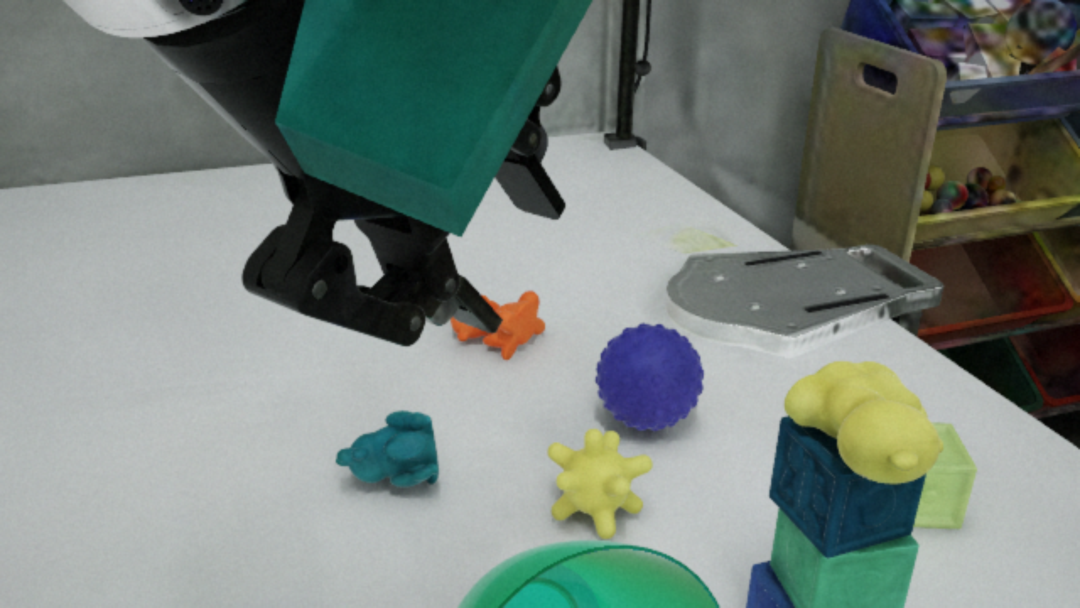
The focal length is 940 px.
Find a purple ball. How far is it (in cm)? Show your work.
Position in the image: (672, 374)
Edge pixels: (596, 376), (703, 376)
Span in the image = 703 - 596 = 107 px
True span ~ 8.4 cm
Depth = focal length * true span / span in the image = 940 * 8.4 / 107 = 73.8 cm
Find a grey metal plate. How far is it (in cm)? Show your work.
Position in the image: (768, 293)
Edge pixels: (666, 309), (941, 295)
Span in the image = sqrt((941 - 666)**2 + (309 - 295)**2) = 275 px
True span ~ 28.4 cm
Depth = focal length * true span / span in the image = 940 * 28.4 / 275 = 97.1 cm
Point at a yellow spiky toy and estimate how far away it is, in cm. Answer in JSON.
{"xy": [584, 480], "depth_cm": 63.1}
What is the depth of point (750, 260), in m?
1.002
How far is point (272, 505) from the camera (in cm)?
67.2
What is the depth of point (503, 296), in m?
0.972
